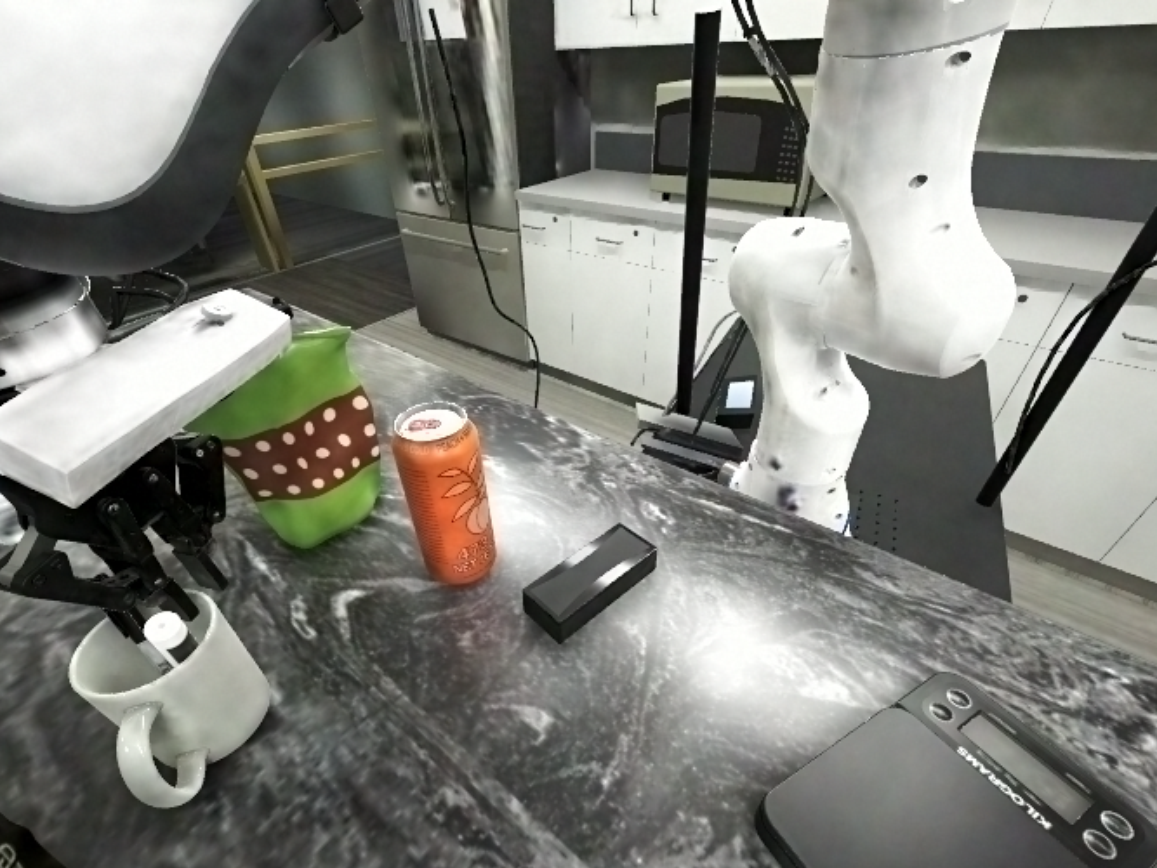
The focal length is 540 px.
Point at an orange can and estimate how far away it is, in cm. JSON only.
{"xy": [438, 486], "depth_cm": 40.1}
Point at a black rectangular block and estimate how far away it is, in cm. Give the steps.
Position in the image: (600, 568)
Opposite edges: (535, 621), (642, 537)
Apparent span = sqrt((642 - 535)^2 + (621 - 537)^2) = 136 px
Real span ≈ 12.1 cm
Depth = focal length * real span / apparent span = 540 * 12.1 / 136 = 48.0 cm
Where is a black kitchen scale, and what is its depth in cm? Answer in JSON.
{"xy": [923, 815], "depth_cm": 30.2}
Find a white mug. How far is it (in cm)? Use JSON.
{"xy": [178, 707], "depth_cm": 32.8}
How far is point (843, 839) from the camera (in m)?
0.294
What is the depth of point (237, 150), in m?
0.161
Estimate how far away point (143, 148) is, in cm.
14.2
